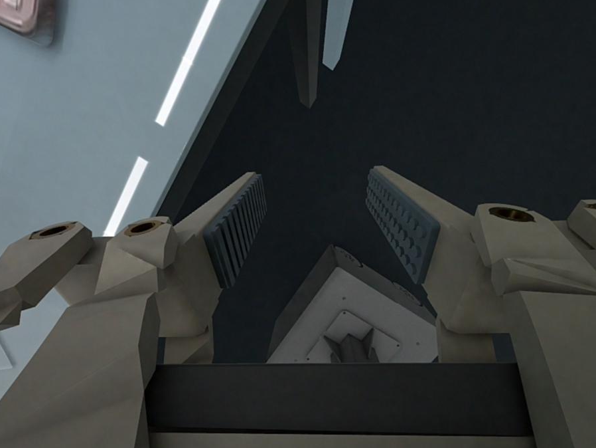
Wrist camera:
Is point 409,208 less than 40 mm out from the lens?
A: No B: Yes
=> A
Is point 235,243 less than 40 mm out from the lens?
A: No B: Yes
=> A
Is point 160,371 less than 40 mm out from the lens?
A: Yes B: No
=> A
